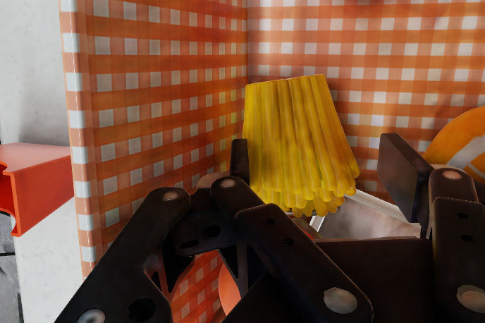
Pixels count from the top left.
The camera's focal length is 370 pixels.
can u tell if the spot at pixel (336,45) is left or right of gripper

Right.

End effector frame, image vertical: up or down toward the spot at pixel (336,45)?

Up.

how far ahead of the gripper tips is the spot at pixel (336,45) along its axis

19 mm.

